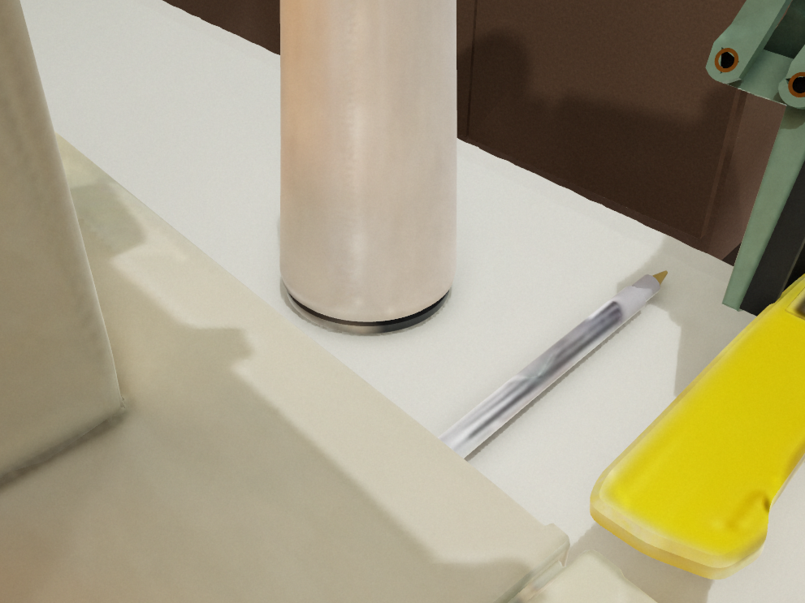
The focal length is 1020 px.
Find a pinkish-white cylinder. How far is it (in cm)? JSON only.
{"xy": [378, 15], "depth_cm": 25.3}
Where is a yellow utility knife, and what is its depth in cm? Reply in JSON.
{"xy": [732, 412], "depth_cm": 22.5}
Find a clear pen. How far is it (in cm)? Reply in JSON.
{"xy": [501, 411], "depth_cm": 27.8}
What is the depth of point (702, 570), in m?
0.199
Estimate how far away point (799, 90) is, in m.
0.244
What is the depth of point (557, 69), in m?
1.557
